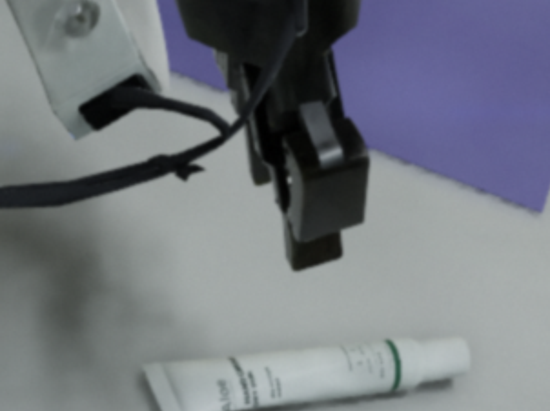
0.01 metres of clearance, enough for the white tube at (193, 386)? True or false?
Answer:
False
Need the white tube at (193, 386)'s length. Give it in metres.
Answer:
About 0.11 metres.
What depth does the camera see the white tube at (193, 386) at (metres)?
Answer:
Close to 1.32 metres.
